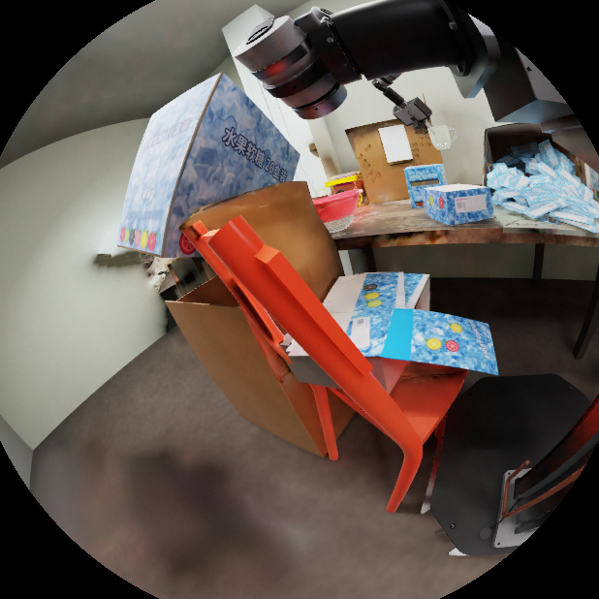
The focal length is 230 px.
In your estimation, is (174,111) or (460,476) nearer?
(460,476)

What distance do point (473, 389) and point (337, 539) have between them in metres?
0.660

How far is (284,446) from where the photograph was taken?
87.6 cm

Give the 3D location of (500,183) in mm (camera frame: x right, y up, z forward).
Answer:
(737, 423, 527)

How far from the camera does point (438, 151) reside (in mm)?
875

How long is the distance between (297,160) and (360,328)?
0.661 metres

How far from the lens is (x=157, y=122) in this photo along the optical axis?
0.397m

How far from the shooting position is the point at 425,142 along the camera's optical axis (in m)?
0.885

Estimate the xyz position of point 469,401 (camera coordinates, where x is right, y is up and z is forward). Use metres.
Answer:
(0.485, -0.292, 0.479)

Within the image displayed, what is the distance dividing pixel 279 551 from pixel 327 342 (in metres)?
0.872

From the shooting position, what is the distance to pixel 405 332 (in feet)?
1.245

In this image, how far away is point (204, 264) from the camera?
6.238 ft

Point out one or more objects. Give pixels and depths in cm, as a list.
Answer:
- blue white cardboard (374,312): 47.7 cm
- blue cardboard box (460,208): 47.5 cm
- clear mug (437,132): 58.9 cm
- orange plastic seat (268,275): 17.3 cm
- blue carton (213,161): 39.8 cm

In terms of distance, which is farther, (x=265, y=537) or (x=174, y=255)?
(x=265, y=537)

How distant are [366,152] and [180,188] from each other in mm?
1131

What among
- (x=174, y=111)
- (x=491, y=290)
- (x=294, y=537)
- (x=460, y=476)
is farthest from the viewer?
(x=491, y=290)

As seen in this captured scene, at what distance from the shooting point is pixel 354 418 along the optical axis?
908mm

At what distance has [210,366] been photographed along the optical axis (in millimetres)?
868
